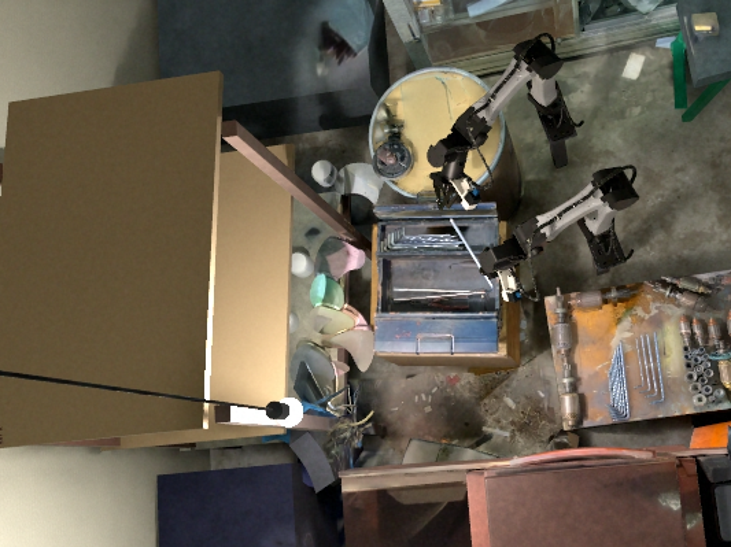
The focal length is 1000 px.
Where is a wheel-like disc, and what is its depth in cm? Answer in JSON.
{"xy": [401, 156], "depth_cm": 291.2}
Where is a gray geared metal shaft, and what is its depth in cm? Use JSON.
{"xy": [568, 414], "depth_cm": 284.9}
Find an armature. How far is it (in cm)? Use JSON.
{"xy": [726, 361], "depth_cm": 280.2}
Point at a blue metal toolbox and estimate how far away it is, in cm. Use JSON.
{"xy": [399, 320], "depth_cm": 286.6}
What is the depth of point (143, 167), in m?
2.15
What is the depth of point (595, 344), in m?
2.92
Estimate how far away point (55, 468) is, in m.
2.50
